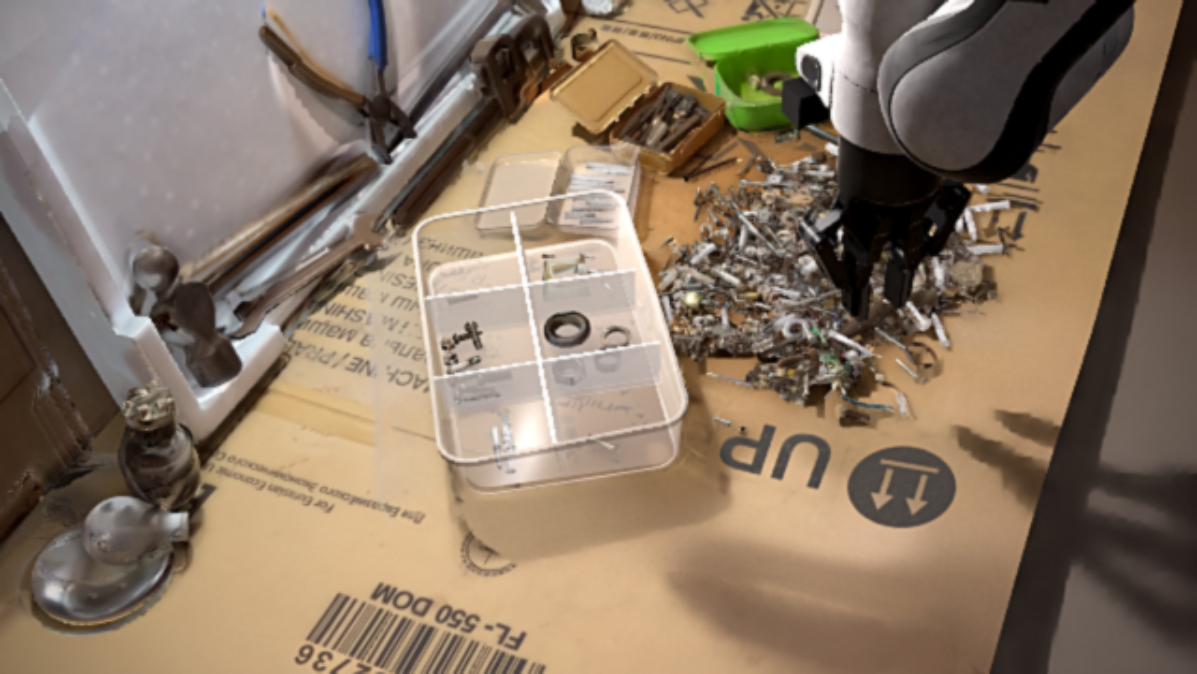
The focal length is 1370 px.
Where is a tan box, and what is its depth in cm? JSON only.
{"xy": [616, 68], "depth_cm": 140.5}
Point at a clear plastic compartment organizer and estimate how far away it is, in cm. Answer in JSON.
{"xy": [631, 412], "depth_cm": 109.9}
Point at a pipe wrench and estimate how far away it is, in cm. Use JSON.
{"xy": [496, 85], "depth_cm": 138.2}
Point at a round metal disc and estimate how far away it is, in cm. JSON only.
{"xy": [101, 590], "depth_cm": 100.0}
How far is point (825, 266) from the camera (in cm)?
98.9
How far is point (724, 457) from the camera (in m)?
1.060
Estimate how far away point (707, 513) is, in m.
1.022
